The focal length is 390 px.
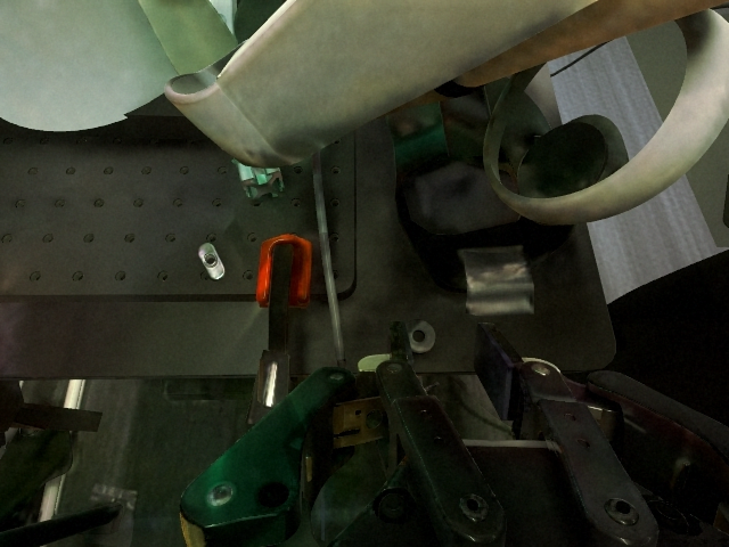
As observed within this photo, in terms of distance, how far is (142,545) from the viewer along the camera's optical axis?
0.90 metres

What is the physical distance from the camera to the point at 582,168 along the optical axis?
17.7 cm

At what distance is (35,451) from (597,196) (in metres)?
1.22

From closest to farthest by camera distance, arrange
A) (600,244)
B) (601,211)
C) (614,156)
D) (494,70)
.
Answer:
(494,70) → (601,211) → (614,156) → (600,244)

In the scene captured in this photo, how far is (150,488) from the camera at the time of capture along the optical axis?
944 millimetres

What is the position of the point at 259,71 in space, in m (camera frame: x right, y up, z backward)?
(-0.025, 0.049, -0.094)

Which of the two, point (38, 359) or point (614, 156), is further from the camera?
point (38, 359)

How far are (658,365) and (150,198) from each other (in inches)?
32.59

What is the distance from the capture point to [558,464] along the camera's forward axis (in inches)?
3.25

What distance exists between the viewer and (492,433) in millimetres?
991

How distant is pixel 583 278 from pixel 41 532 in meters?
0.96

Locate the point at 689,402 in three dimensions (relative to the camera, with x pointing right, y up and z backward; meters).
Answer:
(0.547, -0.217, -0.654)

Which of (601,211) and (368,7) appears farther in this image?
(601,211)

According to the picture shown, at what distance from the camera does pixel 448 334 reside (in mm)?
230

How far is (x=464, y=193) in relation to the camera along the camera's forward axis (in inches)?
10.56

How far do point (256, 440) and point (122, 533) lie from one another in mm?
1131

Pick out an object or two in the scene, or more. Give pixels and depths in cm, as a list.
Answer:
- off-white ring (560, 161): 18.7 cm
- rail nut (216, 274): 22.9 cm

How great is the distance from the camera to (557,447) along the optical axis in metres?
0.08
